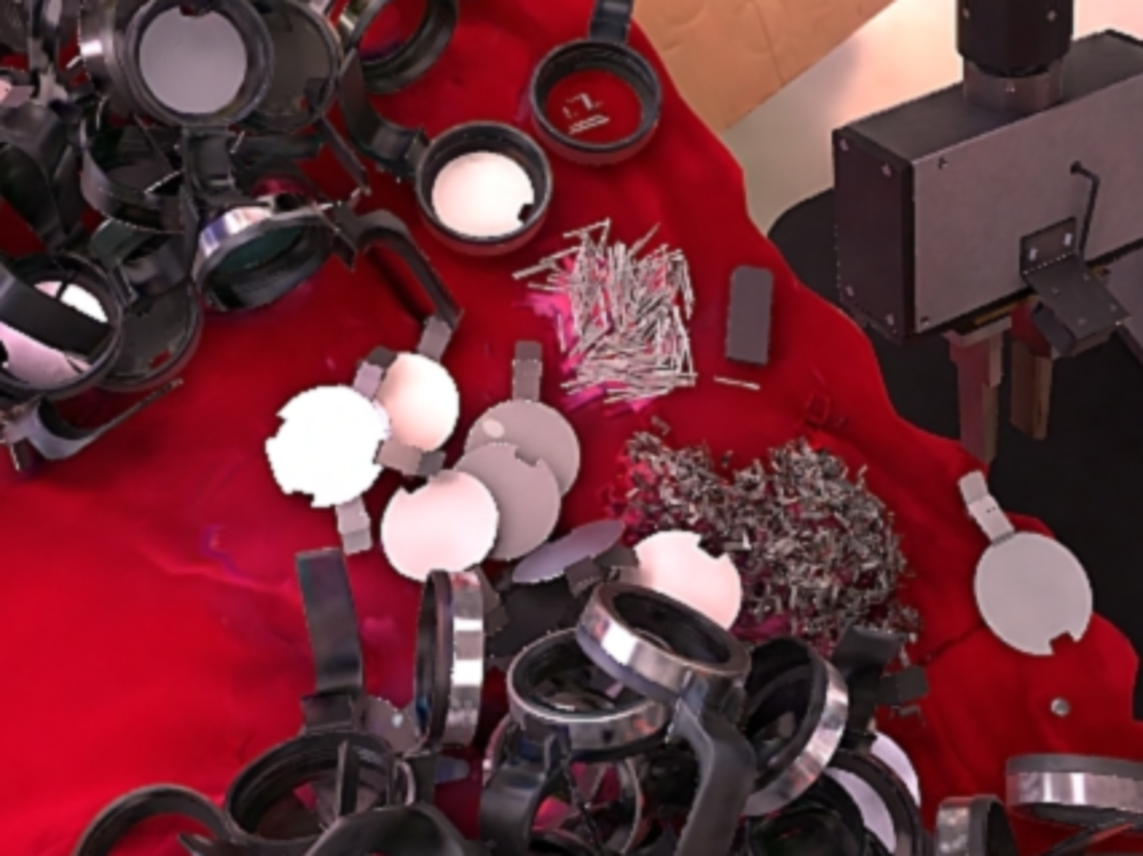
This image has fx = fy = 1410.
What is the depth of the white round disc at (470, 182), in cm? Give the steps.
Real size ≈ 11.6 cm
Edges: (343, 119), (544, 219)
Size in the image = √((544 − 343)² + (219 − 119)²) = 225 px
Distance from the camera = focal length × real size / size in the image = 1410 × 11.6 / 225 = 72.7 cm
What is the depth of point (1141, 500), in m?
1.122
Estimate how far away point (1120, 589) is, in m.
1.089
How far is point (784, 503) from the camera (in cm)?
66.8
